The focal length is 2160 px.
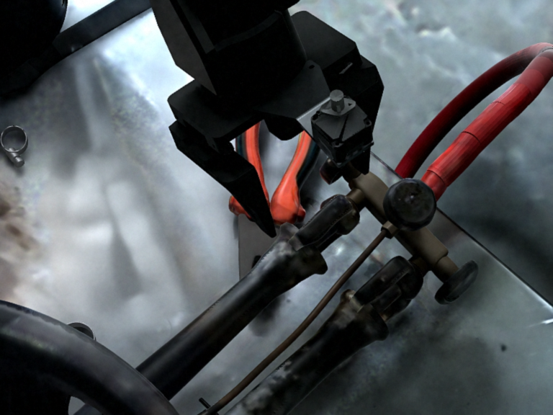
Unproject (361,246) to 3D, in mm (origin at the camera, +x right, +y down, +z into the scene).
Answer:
(57, 26, 1442)

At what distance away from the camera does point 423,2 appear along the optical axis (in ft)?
6.57

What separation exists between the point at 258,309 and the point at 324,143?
7.97 inches

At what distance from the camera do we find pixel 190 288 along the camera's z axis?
4.703 feet

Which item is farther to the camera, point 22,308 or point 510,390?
point 510,390

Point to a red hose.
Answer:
(527,86)

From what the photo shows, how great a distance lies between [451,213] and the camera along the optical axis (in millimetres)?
1927

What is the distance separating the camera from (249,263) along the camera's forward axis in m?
1.42

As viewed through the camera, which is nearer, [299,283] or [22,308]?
[22,308]

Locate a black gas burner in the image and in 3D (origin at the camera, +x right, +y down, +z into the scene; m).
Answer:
(40, 378), at (-0.140, 0.102, 1.285)

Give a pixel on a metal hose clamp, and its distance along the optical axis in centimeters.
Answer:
(11, 154), 146.3 centimeters

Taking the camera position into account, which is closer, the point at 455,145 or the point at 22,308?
the point at 22,308

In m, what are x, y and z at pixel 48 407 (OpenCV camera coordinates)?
(-0.140, 0.123, 1.327)

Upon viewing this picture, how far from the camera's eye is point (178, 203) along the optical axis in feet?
4.78

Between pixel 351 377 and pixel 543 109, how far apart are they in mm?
619

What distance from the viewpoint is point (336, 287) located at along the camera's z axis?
1356mm

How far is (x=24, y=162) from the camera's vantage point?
1.47 meters

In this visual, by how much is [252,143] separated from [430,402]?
8.25 inches

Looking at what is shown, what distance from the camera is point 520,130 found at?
1955 mm

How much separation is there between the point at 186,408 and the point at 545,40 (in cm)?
71.7
